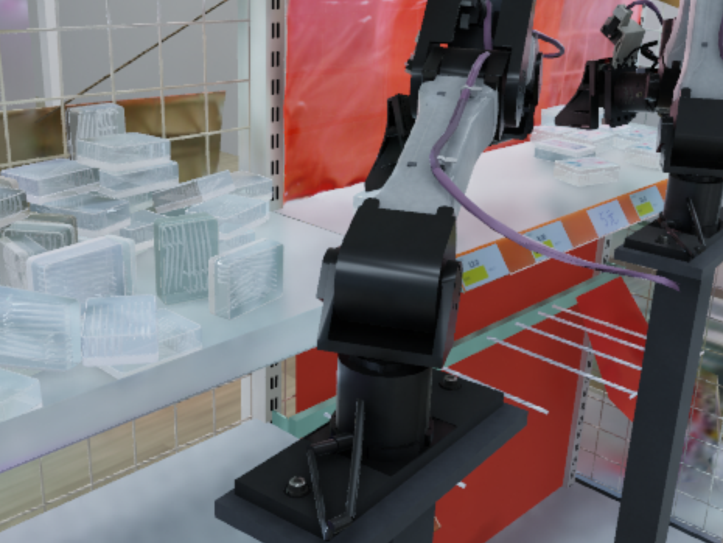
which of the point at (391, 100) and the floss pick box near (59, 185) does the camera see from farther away point at (391, 100)
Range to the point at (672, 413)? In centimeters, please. 114.6
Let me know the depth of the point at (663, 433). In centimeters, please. 116.0
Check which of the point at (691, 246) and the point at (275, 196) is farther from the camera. point at (275, 196)
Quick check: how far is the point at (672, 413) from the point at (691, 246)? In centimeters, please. 23.4
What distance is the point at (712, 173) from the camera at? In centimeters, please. 105.9
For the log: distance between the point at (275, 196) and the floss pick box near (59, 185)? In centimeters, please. 32.5
